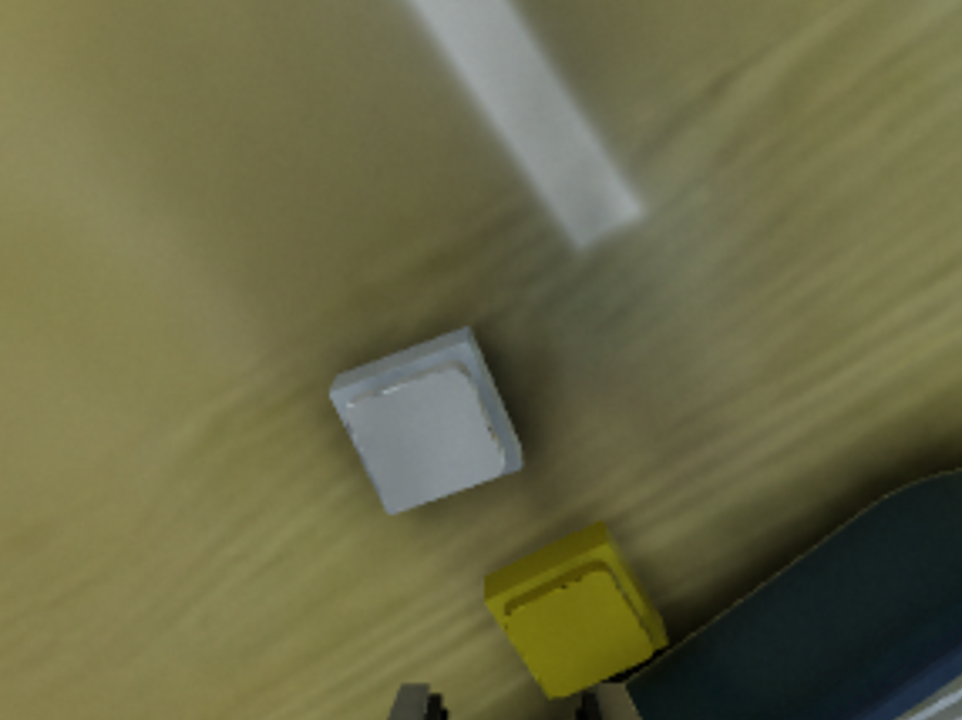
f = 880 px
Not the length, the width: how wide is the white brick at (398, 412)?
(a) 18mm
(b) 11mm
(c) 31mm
(c)
